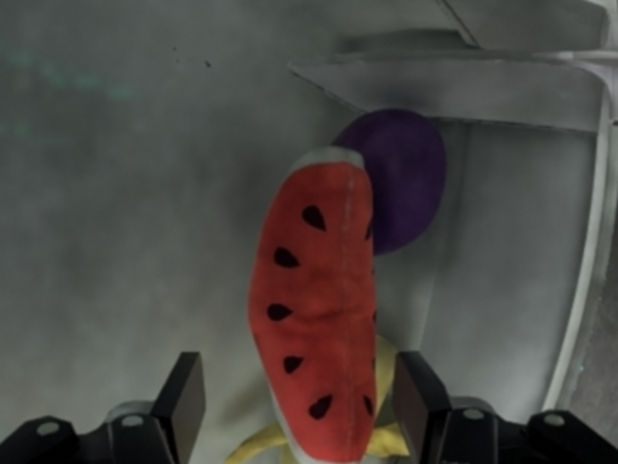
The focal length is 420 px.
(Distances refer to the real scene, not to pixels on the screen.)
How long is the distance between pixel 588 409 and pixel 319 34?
1.06 m

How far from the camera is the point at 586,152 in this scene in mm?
183

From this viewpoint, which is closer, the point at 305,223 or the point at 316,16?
the point at 305,223

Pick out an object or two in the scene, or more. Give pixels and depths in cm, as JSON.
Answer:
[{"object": "watermelon plushy", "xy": [299, 319], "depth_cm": 15.9}]

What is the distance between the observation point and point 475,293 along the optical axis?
213 millimetres

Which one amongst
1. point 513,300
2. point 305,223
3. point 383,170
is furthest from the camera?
point 513,300

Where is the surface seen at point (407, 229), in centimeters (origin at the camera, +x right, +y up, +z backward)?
(4.6, 0.2, -19.1)

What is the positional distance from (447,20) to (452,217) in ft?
0.36

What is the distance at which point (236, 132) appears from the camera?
21.0 cm

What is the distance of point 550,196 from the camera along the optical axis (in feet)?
0.63

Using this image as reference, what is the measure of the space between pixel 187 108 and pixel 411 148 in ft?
0.34

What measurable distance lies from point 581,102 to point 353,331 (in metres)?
0.13

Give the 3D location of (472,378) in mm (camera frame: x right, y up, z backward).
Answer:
(92, -79, -210)

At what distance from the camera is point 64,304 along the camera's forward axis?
14.8 cm

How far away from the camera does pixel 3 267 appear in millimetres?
126

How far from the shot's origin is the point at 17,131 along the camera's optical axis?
0.405 ft

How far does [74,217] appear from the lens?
0.485 ft

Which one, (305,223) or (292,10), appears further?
(292,10)
